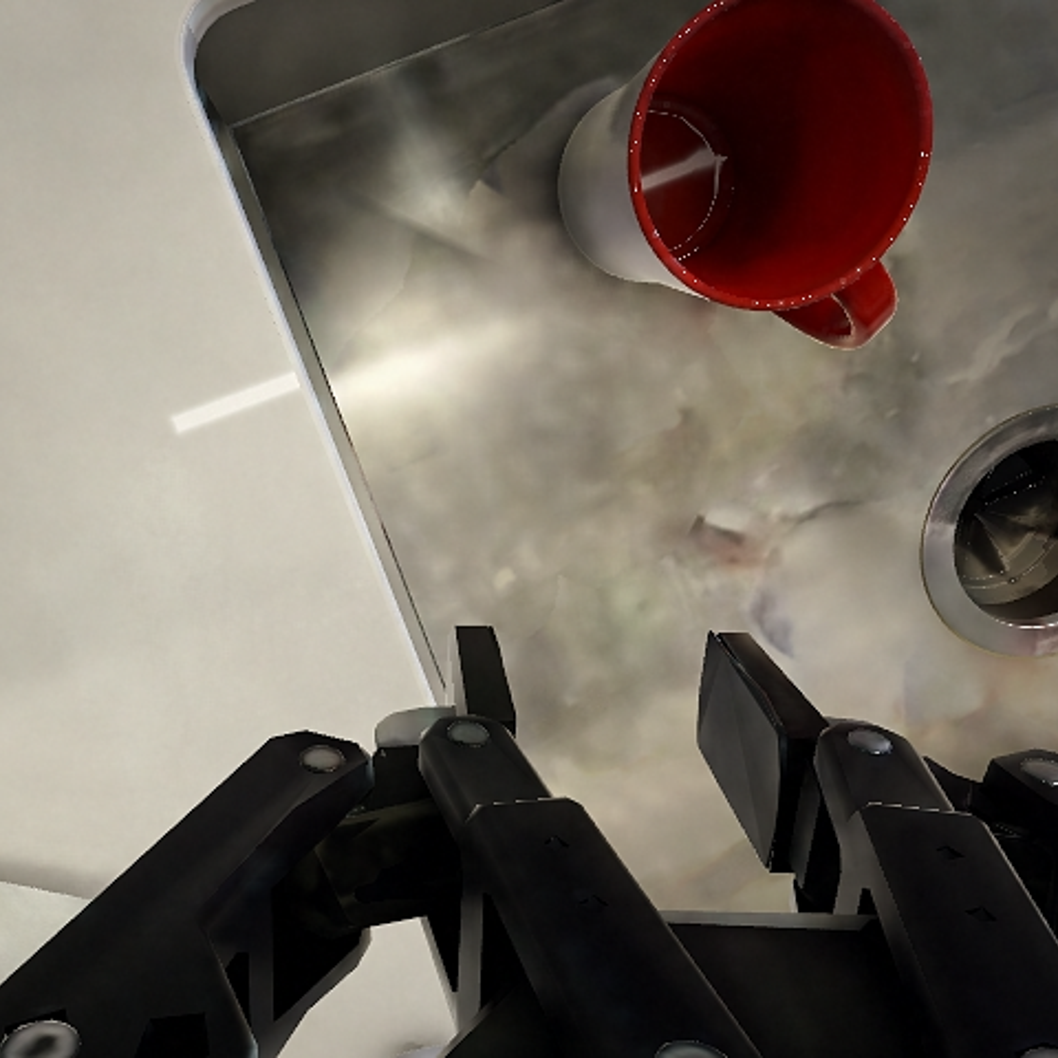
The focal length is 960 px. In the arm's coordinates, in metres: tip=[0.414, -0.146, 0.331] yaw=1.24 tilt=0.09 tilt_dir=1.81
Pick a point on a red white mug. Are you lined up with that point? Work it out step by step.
Red white mug: pixel (792, 212)
Spot straight below the gripper: (439, 455)
Offset right in the picture ~ 0.113 m
Offset up in the picture ~ 0.094 m
Picture right, in the arm's axes = (cos(yaw), sin(yaw)) = (cos(1.24), sin(1.24)) = (0.325, 0.946)
Picture up, in the arm's axes = (-sin(yaw), cos(yaw)) = (-0.946, 0.325)
Move = offset right * picture right + offset up * picture up = 0.113 * (0.325, 0.946) + 0.094 * (-0.946, 0.325) = (-0.052, 0.137) m
Goal = tip + move = (0.414, -0.146) + (-0.052, 0.137) = (0.362, -0.009) m
Length of the move = sqrt((-0.052)**2 + 0.137**2) = 0.147 m
Lined up (within 0.02 m)? 0.147 >= 0.02, so no
